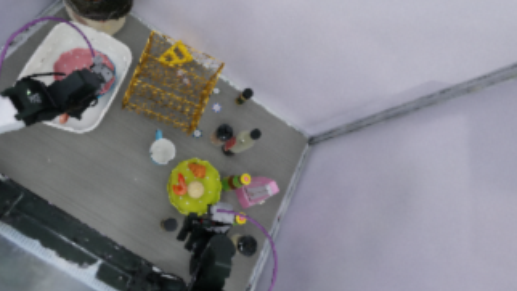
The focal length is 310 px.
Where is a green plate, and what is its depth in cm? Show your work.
Position in the image: (187, 200)
Endpoints: (175, 205), (213, 167)
Size in pixels = √((213 - 175)² + (205 - 167)²) = 54 px
Actual size ≈ 18.9 cm
Depth = focal length × actual size / size in pixels = 310 × 18.9 / 54 = 108.5 cm
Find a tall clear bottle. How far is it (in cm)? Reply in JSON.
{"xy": [249, 140], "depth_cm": 101.9}
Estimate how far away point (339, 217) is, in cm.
95.0
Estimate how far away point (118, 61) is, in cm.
116.8
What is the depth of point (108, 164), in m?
1.044
